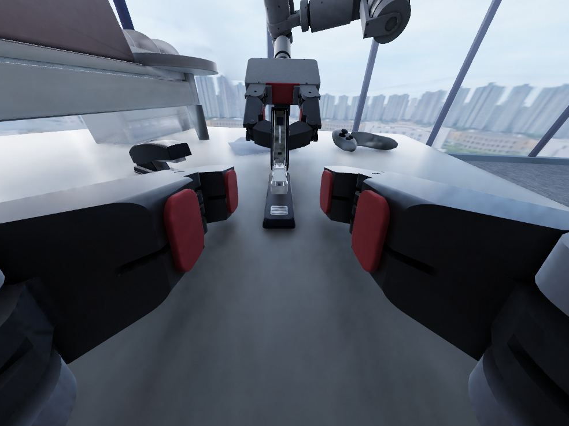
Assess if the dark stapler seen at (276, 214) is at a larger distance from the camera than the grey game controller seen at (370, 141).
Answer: No.
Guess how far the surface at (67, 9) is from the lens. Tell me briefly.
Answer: That's 18.9cm.
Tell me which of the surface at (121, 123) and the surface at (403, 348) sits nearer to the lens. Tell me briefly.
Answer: The surface at (403, 348), it seems.
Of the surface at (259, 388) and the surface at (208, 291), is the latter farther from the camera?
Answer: Yes.
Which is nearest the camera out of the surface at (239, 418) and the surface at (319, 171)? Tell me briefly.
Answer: The surface at (239, 418) is closest.
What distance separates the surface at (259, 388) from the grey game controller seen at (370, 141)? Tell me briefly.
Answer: Around 45.4cm.
